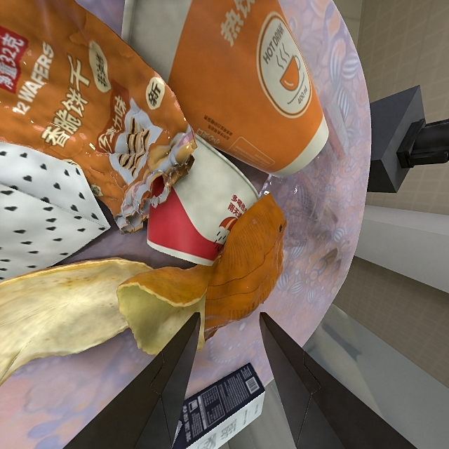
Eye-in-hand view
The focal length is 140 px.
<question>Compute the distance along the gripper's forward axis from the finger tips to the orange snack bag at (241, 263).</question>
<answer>Close to 0.007 meters.</answer>
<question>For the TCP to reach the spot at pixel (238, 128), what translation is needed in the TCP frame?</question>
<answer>Move 0.005 meters to the right, 0.128 meters up and 0.023 meters forward.</answer>
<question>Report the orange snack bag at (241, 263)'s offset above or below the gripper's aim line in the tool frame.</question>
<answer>In the gripper frame, the vertical correction needed to align with the orange snack bag at (241, 263) is 0.040 meters up.</answer>
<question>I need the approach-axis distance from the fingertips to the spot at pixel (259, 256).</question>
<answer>I'd say 0.017 meters.</answer>
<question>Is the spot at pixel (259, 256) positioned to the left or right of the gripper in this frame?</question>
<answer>It's right for the spot at pixel (259, 256).</answer>
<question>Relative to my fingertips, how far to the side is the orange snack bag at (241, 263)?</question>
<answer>Best guess: 0.008 meters to the right.</answer>
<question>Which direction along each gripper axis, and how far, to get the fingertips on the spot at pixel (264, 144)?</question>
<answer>The fingertips will meet the spot at pixel (264, 144) after a gripper-frame move of 0.024 meters to the right, 0.120 meters up and 0.029 meters forward.</answer>
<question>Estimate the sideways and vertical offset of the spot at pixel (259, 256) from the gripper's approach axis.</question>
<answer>The alignment correction needed for the spot at pixel (259, 256) in the end effector's frame is 0.024 meters to the right and 0.040 meters up.</answer>
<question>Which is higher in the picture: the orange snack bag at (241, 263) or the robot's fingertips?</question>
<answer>In the picture, the orange snack bag at (241, 263) appears higher than the robot's fingertips.</answer>
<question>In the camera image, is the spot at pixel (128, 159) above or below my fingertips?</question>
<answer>The spot at pixel (128, 159) appears above the fingertips in the camera image.</answer>
